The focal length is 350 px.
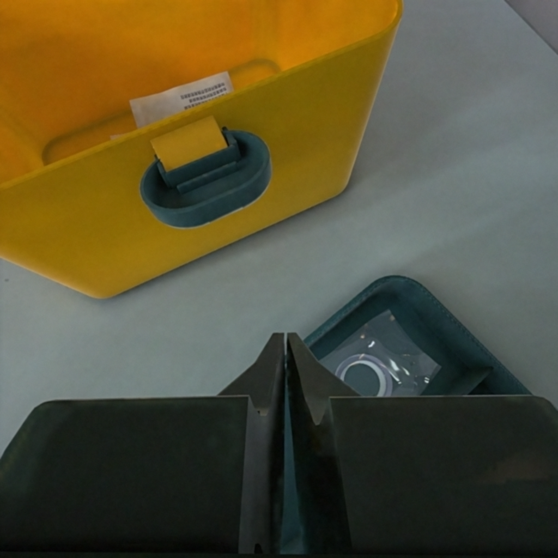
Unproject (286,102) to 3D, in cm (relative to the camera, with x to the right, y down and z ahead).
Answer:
(0.3, -7.4, 14.9)

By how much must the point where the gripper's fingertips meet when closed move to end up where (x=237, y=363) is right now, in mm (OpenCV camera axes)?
(-29, 35, 86)

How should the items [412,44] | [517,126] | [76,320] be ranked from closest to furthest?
[76,320] < [517,126] < [412,44]

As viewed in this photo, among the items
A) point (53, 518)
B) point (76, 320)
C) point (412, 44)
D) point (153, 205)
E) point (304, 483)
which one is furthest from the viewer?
point (412, 44)

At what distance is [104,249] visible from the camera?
18.5cm

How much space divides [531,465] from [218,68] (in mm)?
331

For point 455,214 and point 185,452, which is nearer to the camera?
point 185,452

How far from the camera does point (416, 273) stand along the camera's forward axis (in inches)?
9.48

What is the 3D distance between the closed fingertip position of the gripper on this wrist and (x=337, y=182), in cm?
13.5

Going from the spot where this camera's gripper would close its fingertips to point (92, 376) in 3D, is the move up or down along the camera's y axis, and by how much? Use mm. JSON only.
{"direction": "down", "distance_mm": 43}

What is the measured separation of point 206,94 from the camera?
23.9cm

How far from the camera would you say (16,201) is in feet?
0.430

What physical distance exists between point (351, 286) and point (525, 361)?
0.382 feet

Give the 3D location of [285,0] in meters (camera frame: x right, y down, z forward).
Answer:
(0.005, -0.187, 0.237)

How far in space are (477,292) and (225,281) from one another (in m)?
0.170

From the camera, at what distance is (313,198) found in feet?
0.797

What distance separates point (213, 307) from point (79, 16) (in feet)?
0.655

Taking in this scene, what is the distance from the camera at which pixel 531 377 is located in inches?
8.56

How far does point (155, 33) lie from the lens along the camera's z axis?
247 millimetres

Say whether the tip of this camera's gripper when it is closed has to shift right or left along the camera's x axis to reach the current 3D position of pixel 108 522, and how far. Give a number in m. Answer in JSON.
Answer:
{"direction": "left", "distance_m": 0.016}

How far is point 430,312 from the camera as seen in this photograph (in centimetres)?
21.3

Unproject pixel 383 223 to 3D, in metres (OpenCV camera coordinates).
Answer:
(0.075, -0.040, 0.253)

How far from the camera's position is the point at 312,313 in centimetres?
23.4

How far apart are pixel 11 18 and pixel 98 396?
231mm

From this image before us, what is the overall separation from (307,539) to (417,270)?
0.191 m

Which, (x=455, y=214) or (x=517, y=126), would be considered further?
(x=517, y=126)

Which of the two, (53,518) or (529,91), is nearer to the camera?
(53,518)
